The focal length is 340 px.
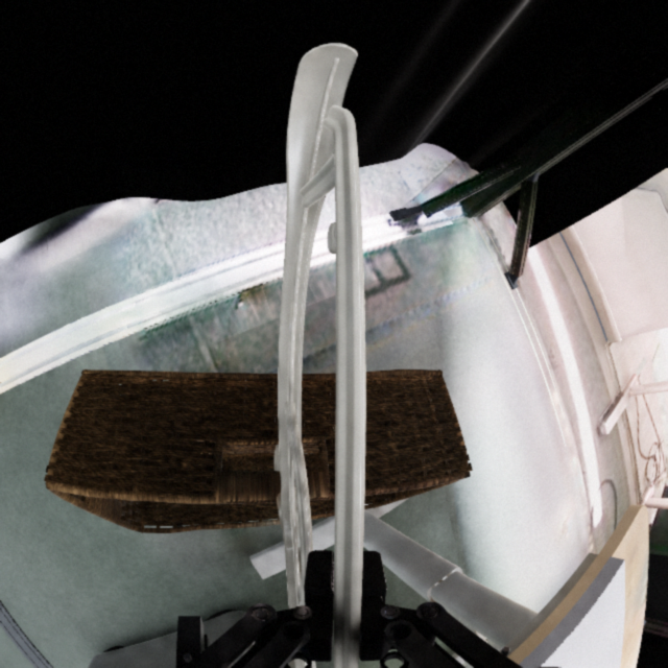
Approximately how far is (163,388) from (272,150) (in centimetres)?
58.6

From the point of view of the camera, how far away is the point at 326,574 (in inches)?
3.12

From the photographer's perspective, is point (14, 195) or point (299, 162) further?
point (14, 195)

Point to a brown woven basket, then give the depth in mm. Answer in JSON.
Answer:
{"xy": [150, 463], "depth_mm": 211}

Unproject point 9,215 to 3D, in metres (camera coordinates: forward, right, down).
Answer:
(0.520, -0.801, -0.293)

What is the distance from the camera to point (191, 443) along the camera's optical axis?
231 millimetres

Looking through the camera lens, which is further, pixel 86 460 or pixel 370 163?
pixel 370 163

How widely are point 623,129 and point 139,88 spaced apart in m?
1.22

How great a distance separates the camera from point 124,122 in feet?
1.55

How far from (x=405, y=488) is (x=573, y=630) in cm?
21.8

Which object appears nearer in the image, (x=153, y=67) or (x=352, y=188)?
(x=352, y=188)

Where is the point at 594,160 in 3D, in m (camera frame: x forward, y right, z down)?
(0.736, 0.818, -0.546)

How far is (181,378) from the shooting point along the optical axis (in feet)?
0.88

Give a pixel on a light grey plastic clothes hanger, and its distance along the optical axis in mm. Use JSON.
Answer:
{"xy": [315, 135], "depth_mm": 132}

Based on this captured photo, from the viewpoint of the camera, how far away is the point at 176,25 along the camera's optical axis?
293 mm

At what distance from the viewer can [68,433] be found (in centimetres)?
20.0

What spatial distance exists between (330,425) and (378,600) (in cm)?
19.9

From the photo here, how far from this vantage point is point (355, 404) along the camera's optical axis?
2.93 inches

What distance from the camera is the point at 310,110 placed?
0.424 feet
